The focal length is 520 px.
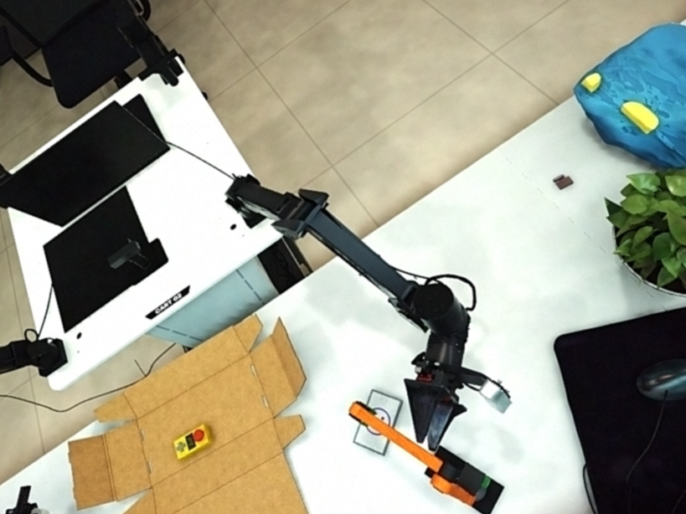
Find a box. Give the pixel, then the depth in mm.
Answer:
[242,503], 942 mm

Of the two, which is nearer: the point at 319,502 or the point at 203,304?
the point at 319,502

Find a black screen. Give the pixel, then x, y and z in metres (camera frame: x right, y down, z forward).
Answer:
(54, 177), at (-0.705, -0.195, 1.222)

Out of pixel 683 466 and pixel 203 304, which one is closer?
pixel 683 466

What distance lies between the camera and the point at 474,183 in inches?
42.59

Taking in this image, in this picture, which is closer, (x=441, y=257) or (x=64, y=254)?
(x=441, y=257)

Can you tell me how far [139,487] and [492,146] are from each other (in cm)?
161.7

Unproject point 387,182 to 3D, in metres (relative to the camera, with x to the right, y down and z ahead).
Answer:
(0.172, -0.295, 2.054)

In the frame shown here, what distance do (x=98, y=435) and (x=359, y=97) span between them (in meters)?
1.728

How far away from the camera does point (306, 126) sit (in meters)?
2.308

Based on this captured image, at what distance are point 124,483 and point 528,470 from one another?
75.4cm

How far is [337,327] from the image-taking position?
3.414 ft

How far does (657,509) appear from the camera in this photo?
757 millimetres

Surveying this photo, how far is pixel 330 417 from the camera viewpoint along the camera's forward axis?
38.22 inches

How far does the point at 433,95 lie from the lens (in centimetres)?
216.1

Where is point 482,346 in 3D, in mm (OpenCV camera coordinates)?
(247, 158, 943)

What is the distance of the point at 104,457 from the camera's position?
103.9 centimetres

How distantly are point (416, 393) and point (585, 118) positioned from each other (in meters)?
0.679

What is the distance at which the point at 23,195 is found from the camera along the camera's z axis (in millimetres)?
1211
